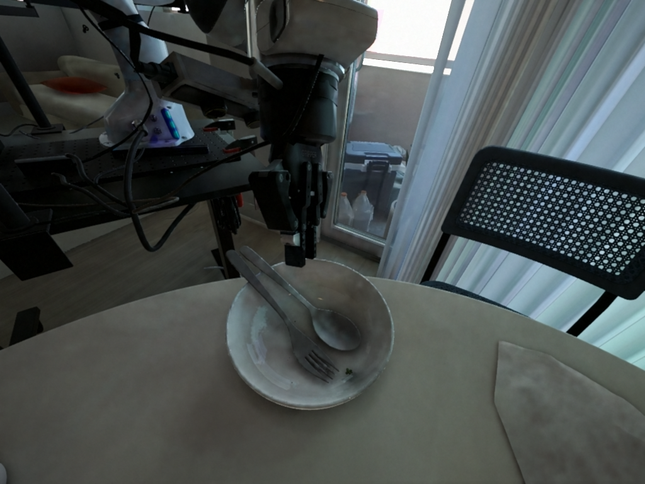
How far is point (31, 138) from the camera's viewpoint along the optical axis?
733 millimetres

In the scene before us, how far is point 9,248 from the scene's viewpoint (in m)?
0.398

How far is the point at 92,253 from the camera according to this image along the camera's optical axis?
1441mm

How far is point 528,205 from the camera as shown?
0.651m

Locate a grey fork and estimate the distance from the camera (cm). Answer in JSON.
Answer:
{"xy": [298, 345], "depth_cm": 28.2}

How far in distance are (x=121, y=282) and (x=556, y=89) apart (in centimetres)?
191.0

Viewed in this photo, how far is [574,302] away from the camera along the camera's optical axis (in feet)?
3.130

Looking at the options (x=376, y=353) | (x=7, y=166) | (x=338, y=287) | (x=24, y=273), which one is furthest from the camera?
(x=7, y=166)

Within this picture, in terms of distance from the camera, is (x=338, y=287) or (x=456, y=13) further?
(x=456, y=13)

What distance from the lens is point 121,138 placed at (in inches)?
24.71

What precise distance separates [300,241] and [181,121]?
2.107 ft

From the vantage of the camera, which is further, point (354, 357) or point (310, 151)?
point (354, 357)

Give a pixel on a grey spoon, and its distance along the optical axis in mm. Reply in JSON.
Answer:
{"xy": [334, 331], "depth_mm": 306}

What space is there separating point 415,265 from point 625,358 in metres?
0.799

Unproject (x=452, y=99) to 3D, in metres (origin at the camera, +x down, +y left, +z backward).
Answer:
(-0.415, -0.380, -0.740)

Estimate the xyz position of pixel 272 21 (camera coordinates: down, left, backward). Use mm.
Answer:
(-155, 35, -178)

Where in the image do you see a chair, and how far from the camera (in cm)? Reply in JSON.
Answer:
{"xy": [629, 281], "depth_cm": 58.8}

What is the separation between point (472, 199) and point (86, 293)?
1691 mm

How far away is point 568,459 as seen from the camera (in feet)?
0.738

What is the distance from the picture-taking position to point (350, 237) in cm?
156.6
